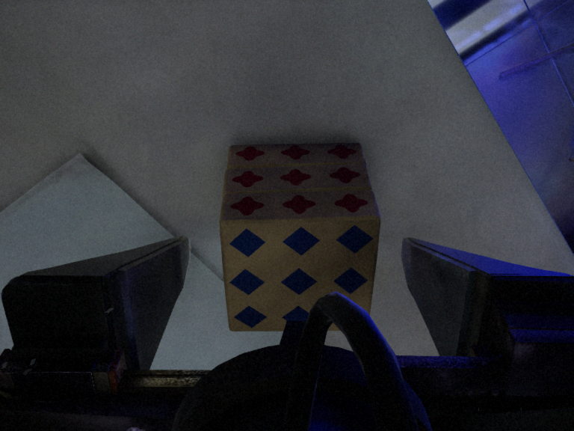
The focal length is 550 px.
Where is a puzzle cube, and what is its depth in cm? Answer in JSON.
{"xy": [277, 253], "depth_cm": 20.2}
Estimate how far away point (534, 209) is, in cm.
26.2
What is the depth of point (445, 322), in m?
0.180
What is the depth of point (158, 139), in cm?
24.0
